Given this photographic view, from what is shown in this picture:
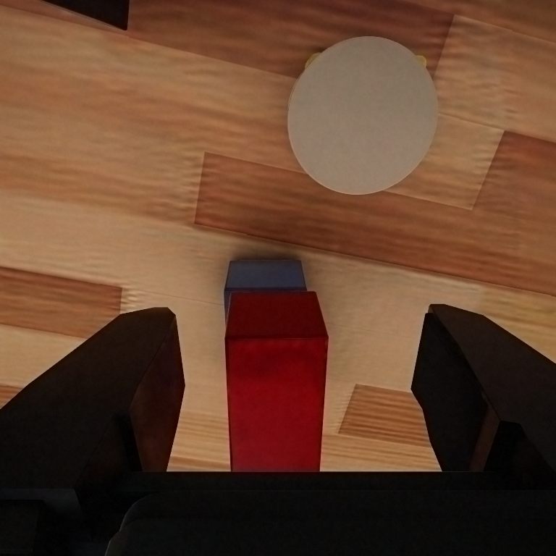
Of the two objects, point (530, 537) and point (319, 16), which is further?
point (319, 16)

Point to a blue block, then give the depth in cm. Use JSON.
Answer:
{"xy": [273, 276], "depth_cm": 15.7}

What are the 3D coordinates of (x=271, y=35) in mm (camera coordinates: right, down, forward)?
(-2, -79, 141)

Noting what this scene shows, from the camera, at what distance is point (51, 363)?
19.1 cm

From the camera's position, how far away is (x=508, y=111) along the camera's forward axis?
153 mm

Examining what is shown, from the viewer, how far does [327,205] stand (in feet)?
0.54

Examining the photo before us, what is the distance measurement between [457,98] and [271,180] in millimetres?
71

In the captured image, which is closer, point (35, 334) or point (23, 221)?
point (23, 221)

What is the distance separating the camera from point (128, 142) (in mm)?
154

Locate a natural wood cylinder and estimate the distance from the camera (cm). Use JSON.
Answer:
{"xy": [363, 104], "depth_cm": 8.3}

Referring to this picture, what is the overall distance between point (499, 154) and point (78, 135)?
0.15 meters

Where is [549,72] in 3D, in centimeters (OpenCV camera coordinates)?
(9.3, -7.1, 14.8)

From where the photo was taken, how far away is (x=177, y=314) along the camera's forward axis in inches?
7.19

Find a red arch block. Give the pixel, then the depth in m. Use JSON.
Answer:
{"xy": [271, 437], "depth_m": 0.135}

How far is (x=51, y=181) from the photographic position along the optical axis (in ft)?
0.52

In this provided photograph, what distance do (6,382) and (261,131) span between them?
0.16 meters

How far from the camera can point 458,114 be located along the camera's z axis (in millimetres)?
153

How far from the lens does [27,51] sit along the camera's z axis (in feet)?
0.46

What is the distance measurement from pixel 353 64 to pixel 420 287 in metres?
0.12

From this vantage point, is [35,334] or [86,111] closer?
[86,111]
